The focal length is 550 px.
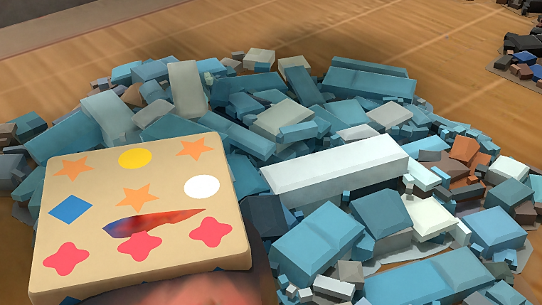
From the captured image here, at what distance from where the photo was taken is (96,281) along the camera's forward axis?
13.4 cm

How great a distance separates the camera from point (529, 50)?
321mm

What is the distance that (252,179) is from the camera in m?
0.215

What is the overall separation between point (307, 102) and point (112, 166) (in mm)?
129

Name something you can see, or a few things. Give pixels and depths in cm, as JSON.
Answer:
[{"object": "long white brick", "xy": [316, 171], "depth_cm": 21.6}, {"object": "patterned beige cube", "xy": [102, 198], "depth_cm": 15.6}]

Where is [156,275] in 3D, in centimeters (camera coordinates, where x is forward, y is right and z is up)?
(13.6, -2.9, -3.1)

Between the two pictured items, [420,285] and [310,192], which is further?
[310,192]

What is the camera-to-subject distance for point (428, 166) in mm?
231

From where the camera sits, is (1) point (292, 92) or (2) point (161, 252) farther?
(1) point (292, 92)

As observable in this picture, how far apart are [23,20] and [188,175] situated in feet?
1.247

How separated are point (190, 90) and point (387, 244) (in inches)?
4.57

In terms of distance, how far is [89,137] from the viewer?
9.95 inches

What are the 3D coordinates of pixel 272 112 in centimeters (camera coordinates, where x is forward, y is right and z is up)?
(24.4, 0.0, 1.8)

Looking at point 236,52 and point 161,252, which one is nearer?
point 161,252

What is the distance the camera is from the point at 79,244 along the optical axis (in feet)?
0.467

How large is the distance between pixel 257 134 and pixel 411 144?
0.230ft

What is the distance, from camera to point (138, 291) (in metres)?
0.136

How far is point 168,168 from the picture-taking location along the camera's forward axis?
166 millimetres
